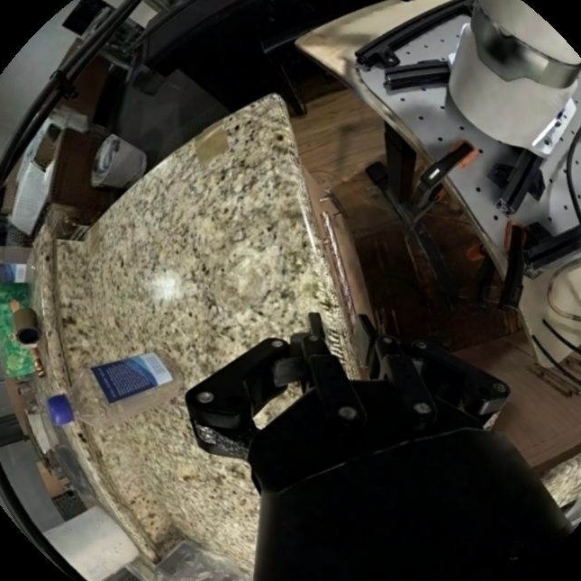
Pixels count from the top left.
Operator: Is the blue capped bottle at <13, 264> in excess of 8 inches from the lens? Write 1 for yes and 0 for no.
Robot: 1
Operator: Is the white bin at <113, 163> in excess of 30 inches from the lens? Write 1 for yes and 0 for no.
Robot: 1
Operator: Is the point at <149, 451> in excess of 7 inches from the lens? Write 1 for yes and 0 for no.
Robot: 1
